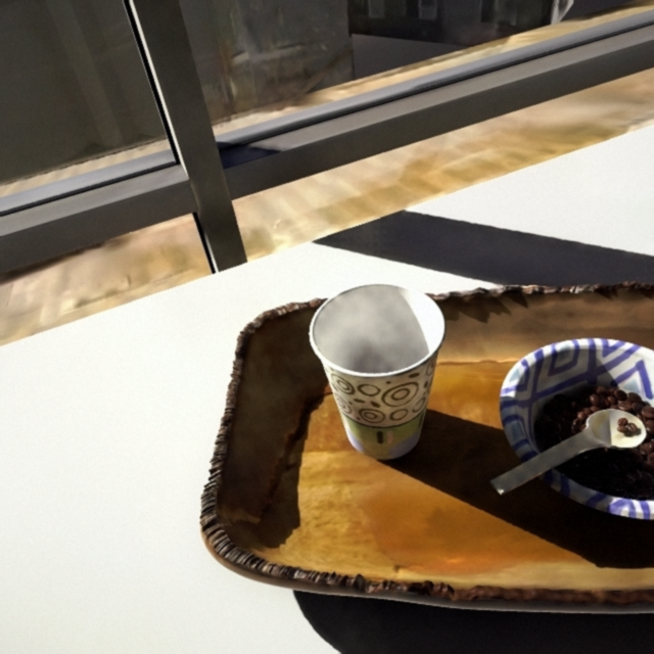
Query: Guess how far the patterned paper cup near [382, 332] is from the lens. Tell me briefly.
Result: Estimated at 42.5 cm.
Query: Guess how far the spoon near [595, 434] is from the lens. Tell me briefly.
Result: Estimated at 40.8 cm.
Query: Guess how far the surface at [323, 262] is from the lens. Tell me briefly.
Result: Estimated at 64.1 cm.
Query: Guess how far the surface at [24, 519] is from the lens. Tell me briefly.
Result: Estimated at 44.7 cm.
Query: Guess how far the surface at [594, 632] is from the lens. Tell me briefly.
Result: Estimated at 34.6 cm.
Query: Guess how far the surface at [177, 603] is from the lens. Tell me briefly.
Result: Estimated at 38.7 cm.
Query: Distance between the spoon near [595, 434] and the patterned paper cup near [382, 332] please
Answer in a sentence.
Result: They're about 16.9 cm apart.
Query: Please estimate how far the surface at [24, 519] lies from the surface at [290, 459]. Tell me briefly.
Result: Approximately 21.7 cm.
